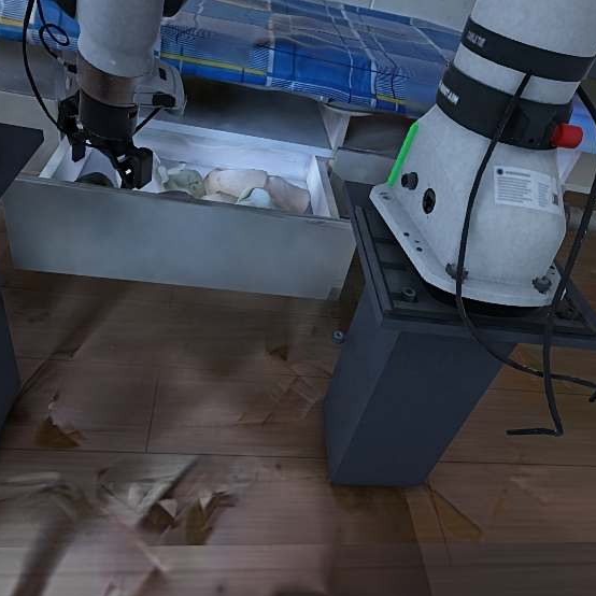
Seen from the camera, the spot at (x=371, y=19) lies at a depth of 115.0 cm.
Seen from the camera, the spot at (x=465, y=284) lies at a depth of 42.5 cm.
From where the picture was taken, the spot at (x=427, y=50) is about 101.0 cm away.
